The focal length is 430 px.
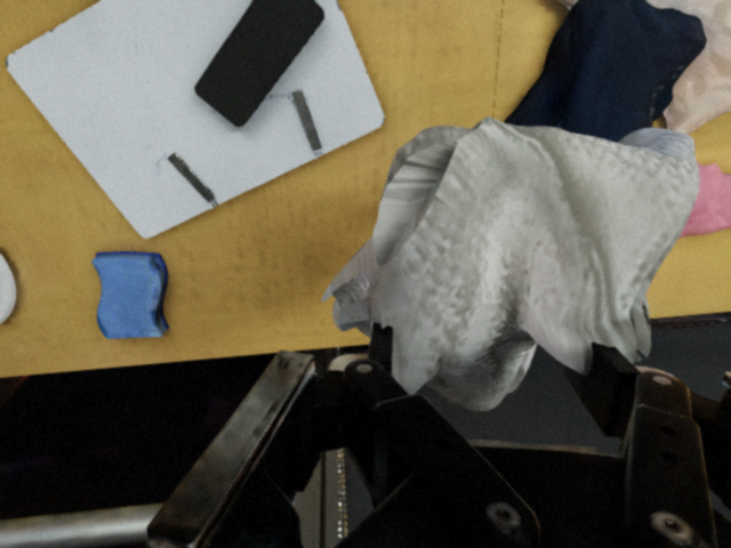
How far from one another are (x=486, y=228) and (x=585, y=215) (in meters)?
0.031

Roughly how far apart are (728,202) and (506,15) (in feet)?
1.145

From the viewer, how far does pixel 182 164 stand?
44.2cm

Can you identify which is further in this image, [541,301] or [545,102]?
[545,102]

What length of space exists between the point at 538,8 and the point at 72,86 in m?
0.446

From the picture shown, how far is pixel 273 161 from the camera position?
1.475 feet

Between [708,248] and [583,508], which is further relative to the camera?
[708,248]

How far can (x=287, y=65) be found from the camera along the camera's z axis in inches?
15.04

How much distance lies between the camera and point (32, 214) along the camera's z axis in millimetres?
465

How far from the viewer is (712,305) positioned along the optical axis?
600mm

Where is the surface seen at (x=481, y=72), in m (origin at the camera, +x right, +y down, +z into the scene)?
(0.116, -0.203, 0.430)

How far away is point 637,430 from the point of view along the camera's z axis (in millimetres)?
88

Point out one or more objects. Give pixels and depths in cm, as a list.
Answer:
- white cloth (478, 249): 15.0 cm
- black eraser (243, 65): 38.0 cm
- blue sponge (125, 304): 50.2 cm

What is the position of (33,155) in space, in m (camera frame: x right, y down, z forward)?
(-0.338, -0.120, 0.436)

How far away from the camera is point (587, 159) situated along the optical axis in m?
0.139

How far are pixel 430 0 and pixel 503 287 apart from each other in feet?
1.157

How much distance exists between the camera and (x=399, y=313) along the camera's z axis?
15.1cm

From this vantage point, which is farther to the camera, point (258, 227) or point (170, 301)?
point (170, 301)
